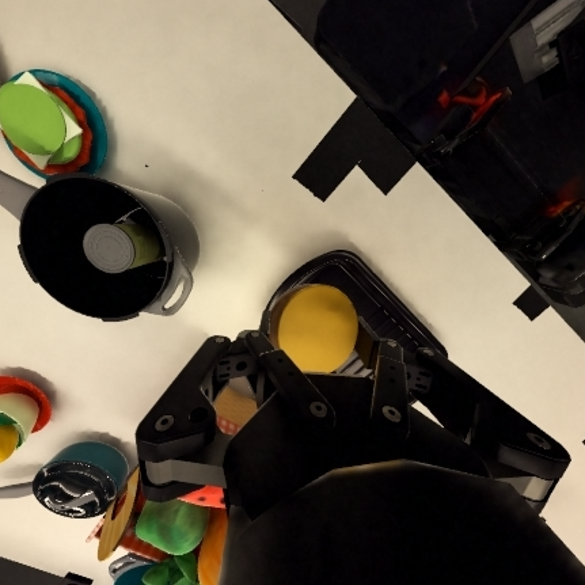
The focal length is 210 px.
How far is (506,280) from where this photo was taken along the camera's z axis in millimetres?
293

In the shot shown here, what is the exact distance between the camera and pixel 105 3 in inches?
6.05

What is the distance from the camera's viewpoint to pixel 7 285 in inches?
9.24

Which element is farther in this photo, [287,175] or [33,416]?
[33,416]

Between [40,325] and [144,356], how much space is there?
0.132 meters

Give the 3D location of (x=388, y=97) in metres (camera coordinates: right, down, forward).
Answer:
(0.123, -0.255, 0.243)

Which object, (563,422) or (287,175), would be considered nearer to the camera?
(287,175)

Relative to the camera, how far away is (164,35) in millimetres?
166

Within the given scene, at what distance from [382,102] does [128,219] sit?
0.345m

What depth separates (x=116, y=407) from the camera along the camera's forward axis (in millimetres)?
310

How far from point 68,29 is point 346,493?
0.379 m

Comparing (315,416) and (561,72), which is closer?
(315,416)

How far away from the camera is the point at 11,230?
21.4 centimetres

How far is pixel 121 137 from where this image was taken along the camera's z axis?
0.631 feet

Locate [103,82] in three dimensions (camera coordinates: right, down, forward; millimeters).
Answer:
(-189, -213, 174)

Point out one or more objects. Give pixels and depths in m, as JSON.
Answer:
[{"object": "black pot", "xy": [65, 223], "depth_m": 0.170}, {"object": "burger lettuce", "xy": [23, 125], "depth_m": 0.159}, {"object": "round cookware", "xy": [63, 489], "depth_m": 0.312}, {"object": "small can", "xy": [118, 238], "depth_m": 0.169}]

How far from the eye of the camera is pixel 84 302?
0.178m

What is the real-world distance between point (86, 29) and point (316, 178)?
0.260 meters
